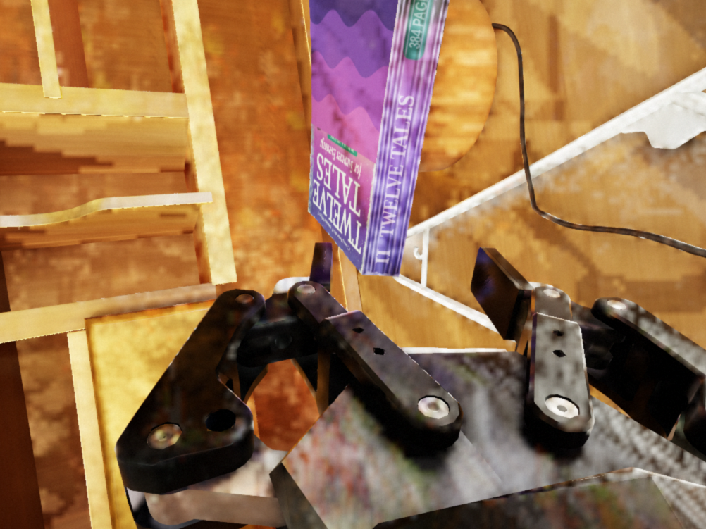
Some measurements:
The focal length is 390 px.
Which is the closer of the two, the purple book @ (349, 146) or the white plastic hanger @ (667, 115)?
The white plastic hanger
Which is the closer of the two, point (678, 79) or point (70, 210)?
Point (678, 79)
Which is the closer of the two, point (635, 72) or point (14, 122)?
Point (635, 72)
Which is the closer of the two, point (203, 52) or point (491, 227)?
Point (491, 227)
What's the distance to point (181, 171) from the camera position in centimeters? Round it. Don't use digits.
Forty centimetres
